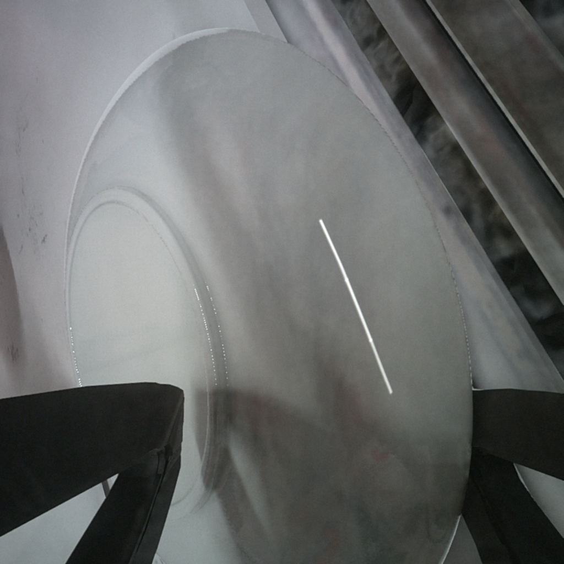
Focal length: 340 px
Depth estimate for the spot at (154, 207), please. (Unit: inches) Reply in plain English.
Measured from the camera, the spot at (154, 207) is 3.1 inches away.
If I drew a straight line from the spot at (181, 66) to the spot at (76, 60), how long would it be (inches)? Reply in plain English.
The spot at (76, 60) lies at a distance from the spot at (181, 66) of about 6.7 inches.
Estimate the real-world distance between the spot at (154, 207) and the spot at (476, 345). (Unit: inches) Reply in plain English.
Measured in 3D, the distance from the spot at (154, 207) to the spot at (476, 345) is 3.5 inches.
